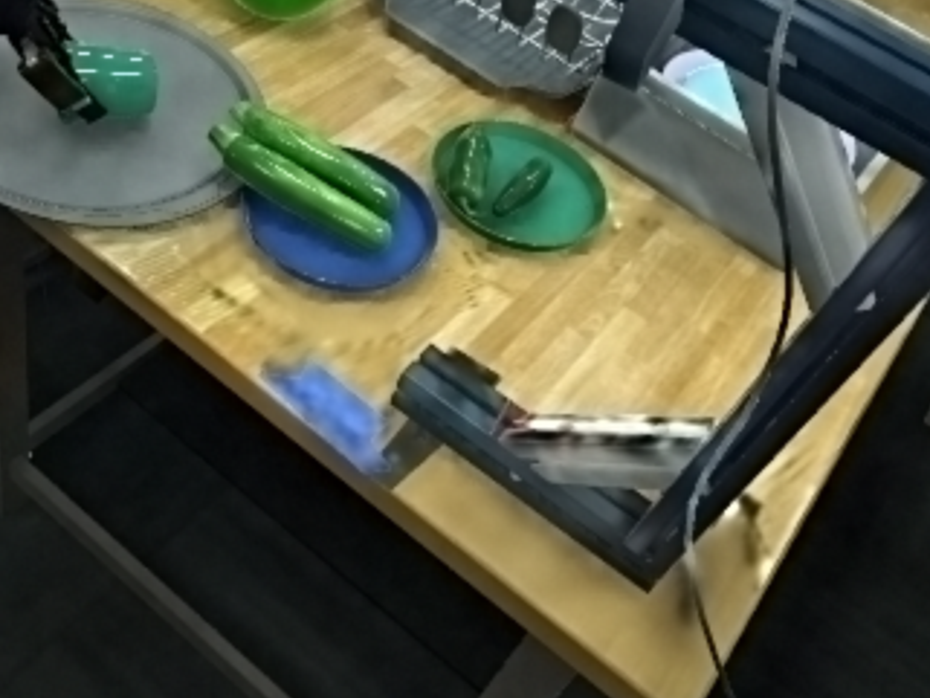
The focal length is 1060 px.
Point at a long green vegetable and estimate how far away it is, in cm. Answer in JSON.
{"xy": [334, 169], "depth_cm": 96.7}
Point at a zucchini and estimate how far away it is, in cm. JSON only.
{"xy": [372, 230], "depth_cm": 94.6}
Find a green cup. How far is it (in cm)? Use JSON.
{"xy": [123, 68], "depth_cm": 96.0}
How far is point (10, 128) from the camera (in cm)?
97.3
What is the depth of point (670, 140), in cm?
109.7
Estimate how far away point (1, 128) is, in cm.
97.0
